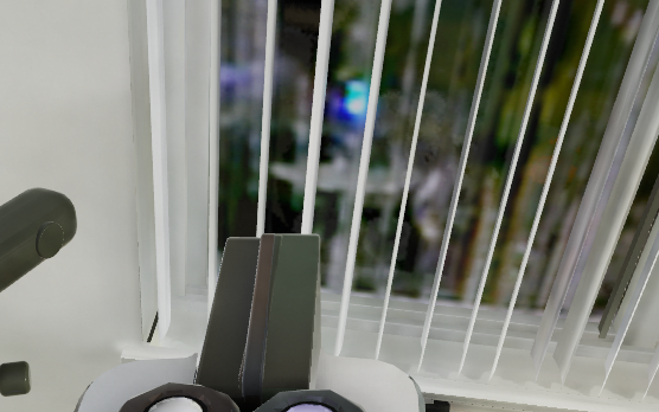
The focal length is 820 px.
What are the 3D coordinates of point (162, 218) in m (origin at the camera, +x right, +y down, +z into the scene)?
(-0.278, 0.021, 1.363)

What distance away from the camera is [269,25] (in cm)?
113.8

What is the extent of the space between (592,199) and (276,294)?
130.3cm

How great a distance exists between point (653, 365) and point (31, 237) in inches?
55.17

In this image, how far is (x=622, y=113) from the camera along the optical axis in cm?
123.2

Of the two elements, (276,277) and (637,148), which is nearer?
(276,277)

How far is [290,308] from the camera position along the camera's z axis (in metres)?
0.094

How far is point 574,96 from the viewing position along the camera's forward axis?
1.176 m

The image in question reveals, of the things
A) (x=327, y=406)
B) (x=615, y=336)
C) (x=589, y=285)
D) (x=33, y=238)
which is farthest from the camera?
(x=615, y=336)

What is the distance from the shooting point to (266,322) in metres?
0.090

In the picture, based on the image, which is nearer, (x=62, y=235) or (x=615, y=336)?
(x=62, y=235)

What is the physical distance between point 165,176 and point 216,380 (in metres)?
1.286

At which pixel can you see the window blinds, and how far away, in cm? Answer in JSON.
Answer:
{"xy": [627, 171], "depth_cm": 130.3}

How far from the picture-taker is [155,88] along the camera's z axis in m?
1.214

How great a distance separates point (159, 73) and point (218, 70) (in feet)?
0.292

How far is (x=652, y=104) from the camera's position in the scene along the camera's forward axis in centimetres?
123.5

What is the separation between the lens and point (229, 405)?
0.240 ft

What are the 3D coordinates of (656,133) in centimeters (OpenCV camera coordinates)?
(48.0, -10.7, 121.0)
